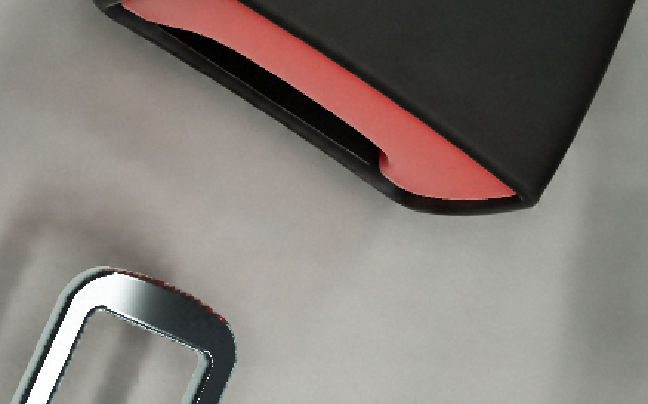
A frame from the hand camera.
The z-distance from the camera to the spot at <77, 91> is 0.154 m.
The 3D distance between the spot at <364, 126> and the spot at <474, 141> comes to 0.015 m.
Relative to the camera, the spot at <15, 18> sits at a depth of 0.150 m.
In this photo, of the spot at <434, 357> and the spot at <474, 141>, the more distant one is the spot at <434, 357>.
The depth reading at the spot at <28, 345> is 0.153 m.
